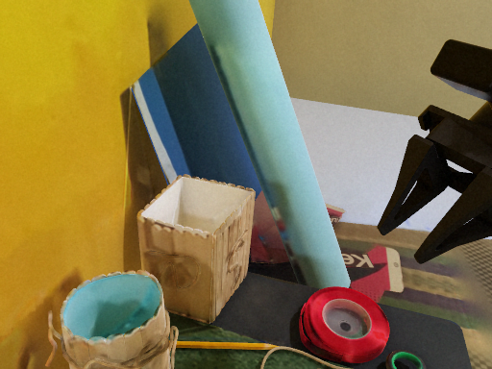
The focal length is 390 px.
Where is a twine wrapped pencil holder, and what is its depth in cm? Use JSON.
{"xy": [125, 301], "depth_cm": 32.4}
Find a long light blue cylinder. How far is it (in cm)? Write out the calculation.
Position in the image: (265, 115)
Opposite edges: (248, 152), (300, 131)
Size in pixels = sqrt((300 - 248)^2 + (152 - 131)^2) = 56 px
True size ≈ 9.7 cm
Distance from the camera = focal length * true size / size in pixels = 390 * 9.7 / 56 = 67.6 cm
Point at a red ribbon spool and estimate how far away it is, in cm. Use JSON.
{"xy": [345, 311], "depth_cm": 46.4}
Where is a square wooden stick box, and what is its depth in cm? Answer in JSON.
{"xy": [194, 255], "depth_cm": 38.8}
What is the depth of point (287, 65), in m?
1.69
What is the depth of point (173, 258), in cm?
39.9
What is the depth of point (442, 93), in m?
1.58
